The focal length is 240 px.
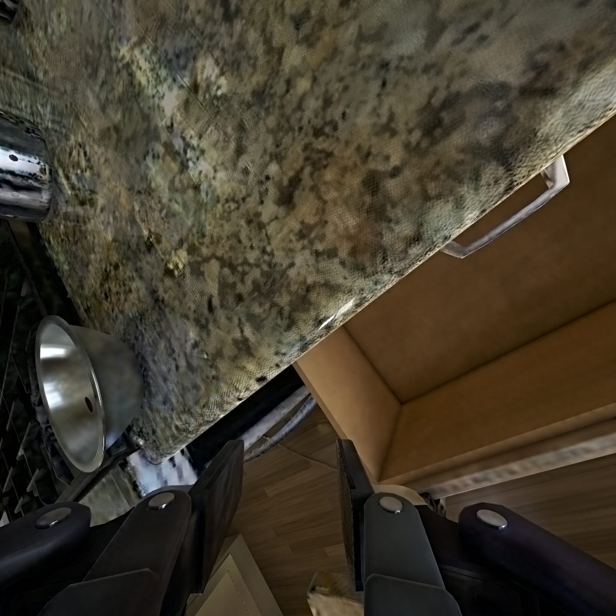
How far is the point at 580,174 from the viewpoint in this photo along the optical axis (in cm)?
38.1

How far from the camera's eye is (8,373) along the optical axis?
383 mm

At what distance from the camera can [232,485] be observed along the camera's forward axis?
82mm

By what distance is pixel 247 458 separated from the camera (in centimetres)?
73.8

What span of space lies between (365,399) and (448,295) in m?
0.267

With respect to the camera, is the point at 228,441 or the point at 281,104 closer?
the point at 228,441

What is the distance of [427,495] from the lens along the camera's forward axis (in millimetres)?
299

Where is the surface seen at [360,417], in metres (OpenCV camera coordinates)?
(0.091, 0.192, 0.421)

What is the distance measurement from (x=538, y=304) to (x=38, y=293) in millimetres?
743

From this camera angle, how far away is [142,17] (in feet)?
0.575

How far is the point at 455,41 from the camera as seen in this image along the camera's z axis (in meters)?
0.092

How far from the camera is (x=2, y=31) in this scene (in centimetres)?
30.5

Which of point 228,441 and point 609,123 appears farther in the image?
point 609,123

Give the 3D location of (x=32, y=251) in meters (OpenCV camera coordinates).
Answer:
(-0.359, -0.074, 0.314)

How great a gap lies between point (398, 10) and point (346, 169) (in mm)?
61

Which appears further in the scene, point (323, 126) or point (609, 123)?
point (609, 123)

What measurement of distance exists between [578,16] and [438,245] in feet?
0.254

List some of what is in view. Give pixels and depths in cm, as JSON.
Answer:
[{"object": "wooden drawer", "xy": [554, 177], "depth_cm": 15.6}, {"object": "empty silver metal bowl", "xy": [63, 370], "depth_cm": 25.3}]
